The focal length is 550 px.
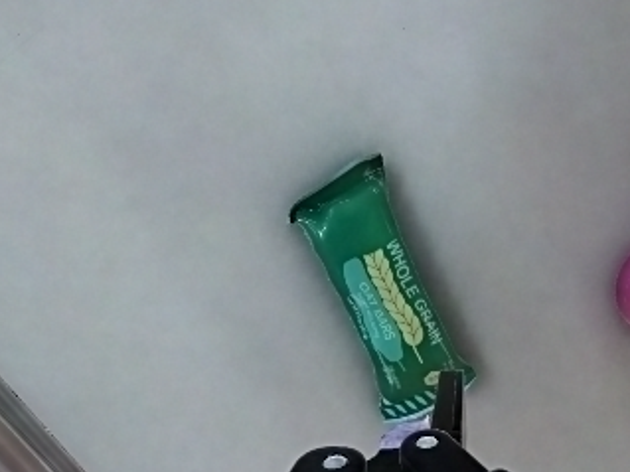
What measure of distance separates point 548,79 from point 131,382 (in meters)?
0.255

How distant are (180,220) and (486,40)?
0.549ft

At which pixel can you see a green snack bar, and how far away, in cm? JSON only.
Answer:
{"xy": [356, 261], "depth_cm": 26.6}

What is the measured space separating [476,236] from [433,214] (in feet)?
0.088

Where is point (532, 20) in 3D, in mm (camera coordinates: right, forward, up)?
(108, 271, 106)

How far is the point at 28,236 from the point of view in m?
0.287

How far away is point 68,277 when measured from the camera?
29.0cm

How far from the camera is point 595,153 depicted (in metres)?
0.281

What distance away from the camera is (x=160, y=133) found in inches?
11.02

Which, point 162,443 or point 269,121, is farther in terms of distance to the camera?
point 162,443

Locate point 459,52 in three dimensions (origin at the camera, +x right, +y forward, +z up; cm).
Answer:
(7.2, 27.3, 8.8)

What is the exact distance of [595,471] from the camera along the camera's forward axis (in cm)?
31.5

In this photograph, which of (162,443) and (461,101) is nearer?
(461,101)

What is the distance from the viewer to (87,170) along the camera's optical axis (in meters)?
0.283

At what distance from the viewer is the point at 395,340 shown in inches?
10.75

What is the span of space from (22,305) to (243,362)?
3.71 inches

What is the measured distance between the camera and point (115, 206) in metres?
0.285
